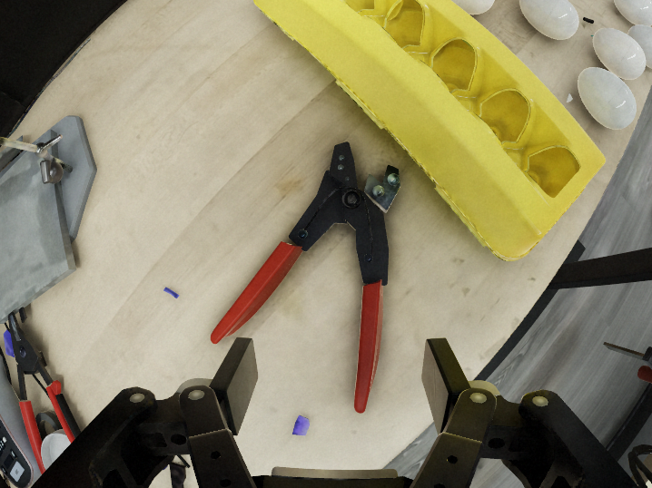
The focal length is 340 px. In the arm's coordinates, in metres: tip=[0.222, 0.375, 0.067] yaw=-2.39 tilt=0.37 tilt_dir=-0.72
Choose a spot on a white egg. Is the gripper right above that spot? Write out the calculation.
White egg: at (619, 63)
Going straight down, the gripper lands at: (346, 328)
Offset right in the picture ≈ 0.261 m
Offset up in the picture ≈ 0.222 m
Picture right, in the arm's axes = (cos(yaw), sin(yaw)) = (cos(-2.39), sin(-2.39)) = (-0.731, -0.683)
Picture up, in the arm's axes = (-sin(yaw), cos(yaw)) = (0.683, -0.731)
Move = offset right · picture right + offset up · picture up = 0.261 · (-0.731, -0.683) + 0.222 · (0.683, -0.731) = (-0.039, -0.341) m
Target = tip + move = (0.222, 0.375) + (-0.039, -0.341) = (0.183, 0.034) m
Distance to move = √((-0.039)² + (-0.341)²) = 0.343 m
Lined up (within 0.02 m)? 0.343 ≥ 0.02, so no
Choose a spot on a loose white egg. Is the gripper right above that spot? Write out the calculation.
Loose white egg: at (558, 22)
Going straight down, the gripper lands at: (346, 328)
Offset right in the picture ≈ 0.191 m
Offset up in the picture ≈ 0.248 m
Picture right, in the arm's axes = (cos(yaw), sin(yaw)) = (cos(-2.39), sin(-2.39)) = (-0.731, -0.683)
Picture up, in the arm's axes = (-sin(yaw), cos(yaw)) = (0.683, -0.731)
Move = offset right · picture right + offset up · picture up = 0.191 · (-0.731, -0.683) + 0.248 · (0.683, -0.731) = (0.030, -0.312) m
Target = tip + move = (0.222, 0.375) + (0.030, -0.312) = (0.252, 0.063) m
Distance to move = √(0.030² + (-0.312)²) = 0.313 m
Lined up (within 0.02 m)? 0.313 ≥ 0.02, so no
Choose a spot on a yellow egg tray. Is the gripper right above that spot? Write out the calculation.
Yellow egg tray: at (367, 44)
Going straight down, the gripper lands at: (346, 328)
Offset right in the picture ≈ 0.014 m
Offset up in the picture ≈ 0.166 m
Picture right, in the arm's axes = (cos(yaw), sin(yaw)) = (cos(-2.39), sin(-2.39)) = (-0.731, -0.683)
Picture up, in the arm's axes = (-sin(yaw), cos(yaw)) = (0.683, -0.731)
Move = offset right · picture right + offset up · picture up = 0.014 · (-0.731, -0.683) + 0.166 · (0.683, -0.731) = (0.103, -0.131) m
Target = tip + move = (0.222, 0.375) + (0.103, -0.131) = (0.325, 0.244) m
Distance to move = √(0.103² + (-0.131)²) = 0.167 m
Lined up (within 0.02 m)? 0.167 ≥ 0.02, so no
